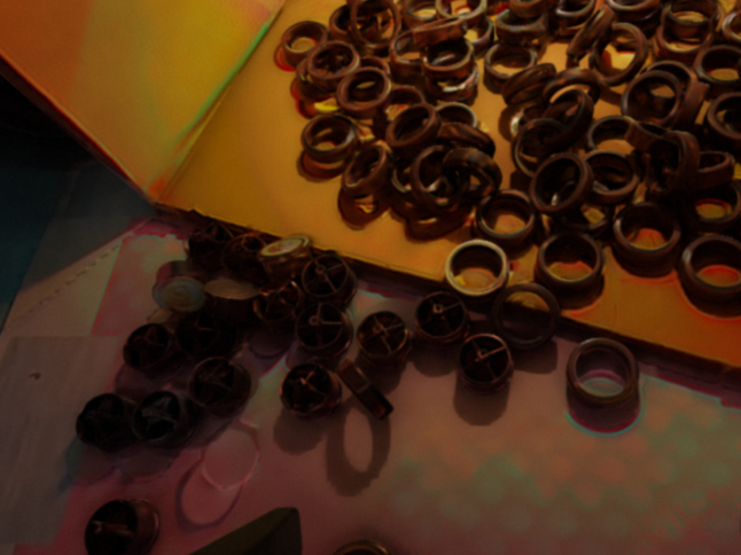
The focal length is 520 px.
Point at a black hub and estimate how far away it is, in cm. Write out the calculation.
Pixel: (107, 434)
Edges: (105, 451), (108, 393)
Size in pixels = sqrt((108 - 105)^2 + (451 - 393)^2) = 58 px
True size ≈ 2.9 cm
Distance from the camera = focal length * true size / size in pixels = 520 * 2.9 / 58 = 26.0 cm
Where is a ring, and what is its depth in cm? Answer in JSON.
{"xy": [434, 73], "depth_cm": 30.7}
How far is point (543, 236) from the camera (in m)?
0.275
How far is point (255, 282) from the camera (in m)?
0.291
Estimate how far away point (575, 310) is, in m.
0.257
